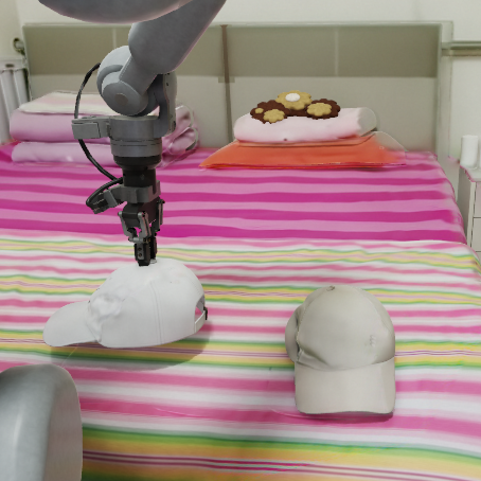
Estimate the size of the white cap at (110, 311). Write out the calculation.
Actual size ≈ 27.6 cm
Edges: (44, 326), (203, 292)
Apparent size = √((203 − 44)² + (326 − 292)²) = 163 px
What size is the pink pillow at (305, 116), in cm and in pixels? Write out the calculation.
Actual size ≈ 56.5 cm
Edges: (242, 116), (375, 116)
Apparent size = 375 − 242 = 133 px
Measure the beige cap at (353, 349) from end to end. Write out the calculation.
Actual size ≈ 18.1 cm
Edges: (286, 349), (394, 349)
Apparent size = 394 − 286 = 108 px
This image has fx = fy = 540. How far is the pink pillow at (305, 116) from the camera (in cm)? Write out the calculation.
Depth = focal length × actual size / apparent size = 540 × 56.5 / 133 = 229.4 cm
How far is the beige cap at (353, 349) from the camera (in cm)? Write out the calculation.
Depth = focal length × actual size / apparent size = 540 × 18.1 / 108 = 90.5 cm
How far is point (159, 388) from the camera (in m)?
0.845
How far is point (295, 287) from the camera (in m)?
1.123
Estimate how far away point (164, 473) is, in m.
0.729
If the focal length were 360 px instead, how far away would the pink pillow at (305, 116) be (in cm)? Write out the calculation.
Depth = focal length × actual size / apparent size = 360 × 56.5 / 133 = 152.9 cm
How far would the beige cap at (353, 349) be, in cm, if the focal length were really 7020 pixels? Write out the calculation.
Depth = focal length × actual size / apparent size = 7020 × 18.1 / 108 = 1176.5 cm
